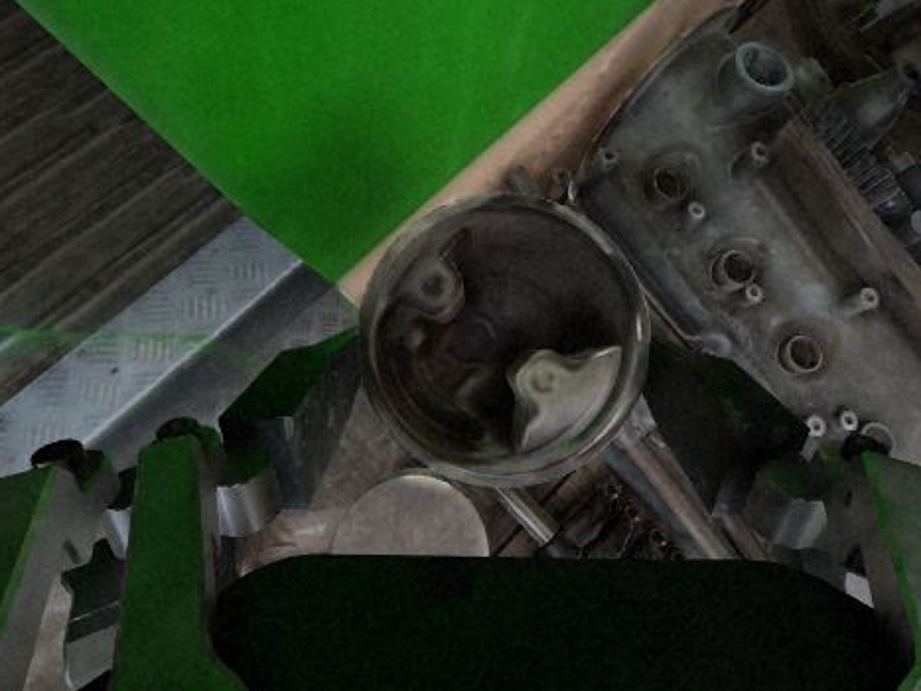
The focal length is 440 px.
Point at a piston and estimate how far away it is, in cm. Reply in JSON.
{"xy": [501, 395], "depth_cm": 16.7}
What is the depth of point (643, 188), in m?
0.293
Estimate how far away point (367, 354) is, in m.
0.112
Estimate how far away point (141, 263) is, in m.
0.427
